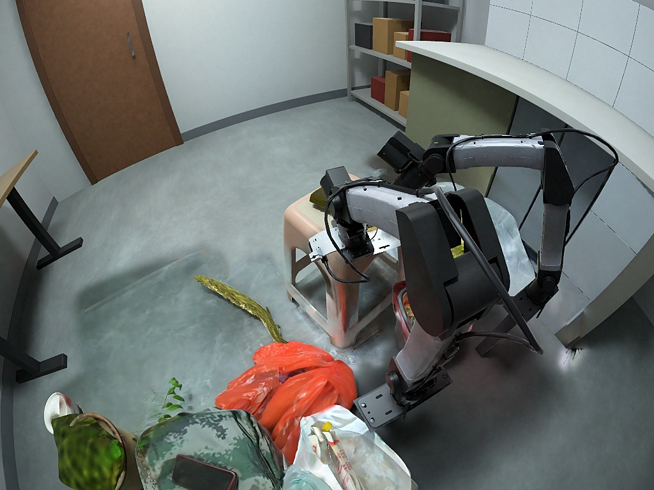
<question>How much distance separates the camera from point (304, 284)? In inches, please. Answer in JSON.</question>
<answer>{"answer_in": 47.7}</answer>
<question>Estimate the distance between the camera and point (510, 200). In inches, please. Answer in JSON.</question>
<answer>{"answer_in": 44.6}</answer>
<question>Point (258, 307) to point (304, 284), how far? In inches, please. Answer in JSON.</question>
<answer>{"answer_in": 9.3}</answer>
<question>How far is point (240, 383) from where the picture was taken? In inches, please. Answer in JSON.</question>
<answer>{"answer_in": 31.6}</answer>
<question>Figure out the depth difference between point (301, 131) and the closer point (515, 34)
In inches, please. Answer in JSON.</question>
<answer>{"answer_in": 40.7}</answer>
<question>what's the real distance point (301, 131) to point (515, 34)
In inches, please. Answer in JSON.</question>
<answer>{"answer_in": 67.6}</answer>
<question>Is the separation between point (230, 462) and the camera under 8.6 in? Answer in JSON.</question>
<answer>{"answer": false}</answer>
<question>What distance separates point (258, 307) from the camera? In inches, please. Answer in JSON.</question>
<answer>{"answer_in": 41.8}</answer>
